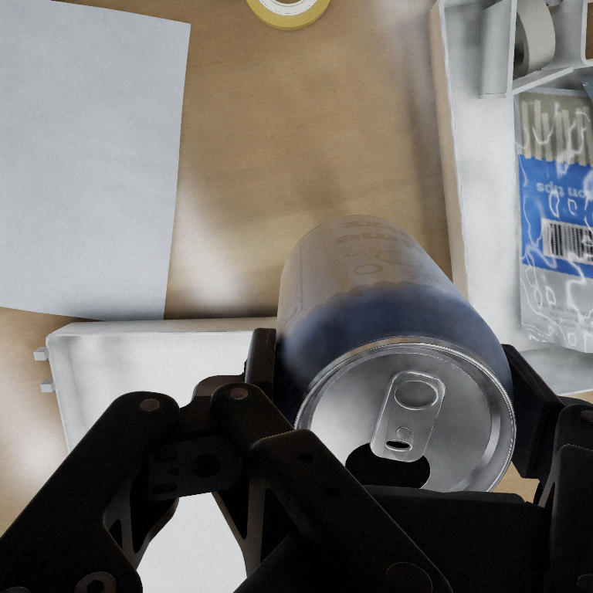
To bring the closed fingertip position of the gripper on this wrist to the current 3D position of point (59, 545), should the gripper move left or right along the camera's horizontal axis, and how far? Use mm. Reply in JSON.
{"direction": "left", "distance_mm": 59}

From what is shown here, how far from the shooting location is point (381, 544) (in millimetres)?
73

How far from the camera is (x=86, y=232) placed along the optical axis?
293mm

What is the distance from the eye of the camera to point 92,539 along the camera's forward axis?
7.5 cm

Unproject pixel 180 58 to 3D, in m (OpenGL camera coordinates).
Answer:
(-0.058, 0.119, -0.264)

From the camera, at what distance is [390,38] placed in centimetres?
26.2

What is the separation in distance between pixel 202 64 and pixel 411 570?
0.844 ft

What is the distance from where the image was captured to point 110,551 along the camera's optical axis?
0.074m

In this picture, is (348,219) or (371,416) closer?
(371,416)

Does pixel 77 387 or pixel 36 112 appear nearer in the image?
pixel 36 112

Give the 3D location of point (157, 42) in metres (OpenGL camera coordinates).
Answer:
(-0.069, 0.126, -0.261)

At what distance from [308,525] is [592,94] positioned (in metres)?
0.254

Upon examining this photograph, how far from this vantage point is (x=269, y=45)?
0.263 metres

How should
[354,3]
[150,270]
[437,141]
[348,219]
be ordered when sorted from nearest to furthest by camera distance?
[348,219] → [354,3] → [437,141] → [150,270]

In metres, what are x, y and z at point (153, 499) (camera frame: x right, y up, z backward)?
(-0.030, -0.042, -0.109)

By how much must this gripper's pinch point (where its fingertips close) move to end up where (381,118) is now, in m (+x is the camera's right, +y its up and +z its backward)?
(0.018, 0.112, -0.106)

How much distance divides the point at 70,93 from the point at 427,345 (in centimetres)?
23.9

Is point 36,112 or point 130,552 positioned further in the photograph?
point 36,112

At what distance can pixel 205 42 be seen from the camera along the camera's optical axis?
263mm

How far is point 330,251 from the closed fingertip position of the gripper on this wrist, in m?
0.038

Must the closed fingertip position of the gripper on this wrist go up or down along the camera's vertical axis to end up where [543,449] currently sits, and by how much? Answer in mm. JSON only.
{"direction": "down", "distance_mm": 18}

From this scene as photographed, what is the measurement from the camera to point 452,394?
0.413ft

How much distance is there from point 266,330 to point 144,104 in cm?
17.3

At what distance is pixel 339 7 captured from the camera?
257 millimetres

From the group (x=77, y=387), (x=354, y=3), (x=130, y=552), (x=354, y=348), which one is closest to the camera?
(x=130, y=552)

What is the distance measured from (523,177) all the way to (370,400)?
0.666 feet

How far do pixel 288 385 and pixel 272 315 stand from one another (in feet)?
0.594
